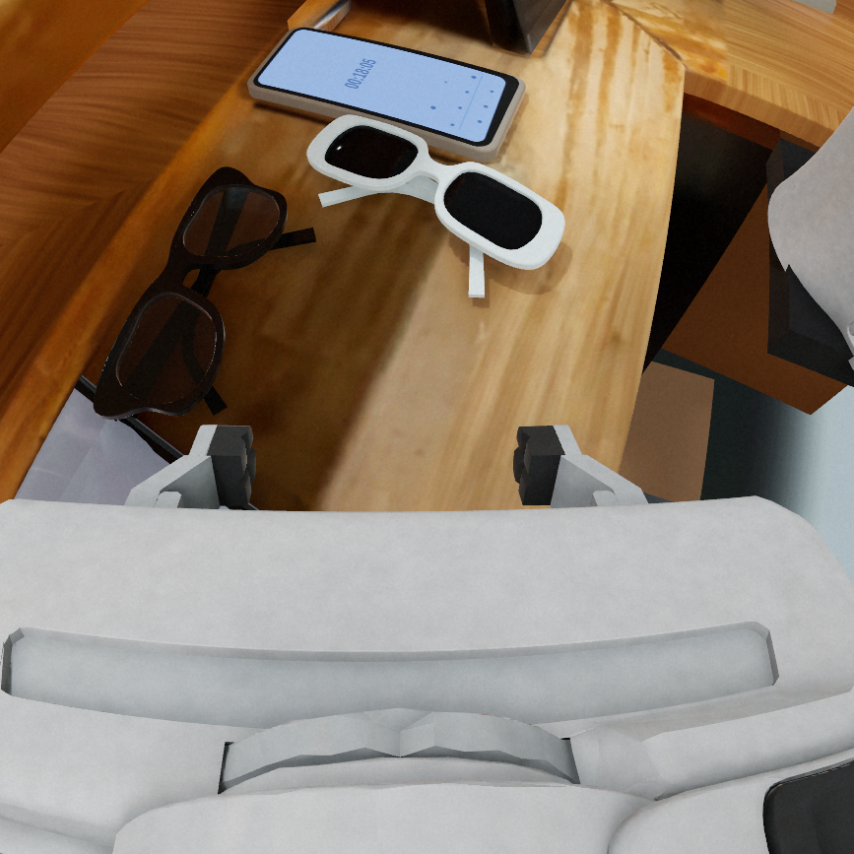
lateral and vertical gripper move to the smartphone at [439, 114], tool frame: 4.1 cm right; 6.6 cm up
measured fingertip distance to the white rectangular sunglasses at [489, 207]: 19.2 cm
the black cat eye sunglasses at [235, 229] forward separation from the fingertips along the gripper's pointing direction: 17.7 cm
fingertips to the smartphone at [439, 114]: 28.4 cm
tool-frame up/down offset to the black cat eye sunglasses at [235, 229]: 1.5 cm up
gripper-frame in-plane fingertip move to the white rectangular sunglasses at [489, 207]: 6.0 cm right; 2.6 cm up
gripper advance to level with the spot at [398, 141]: 22.5 cm
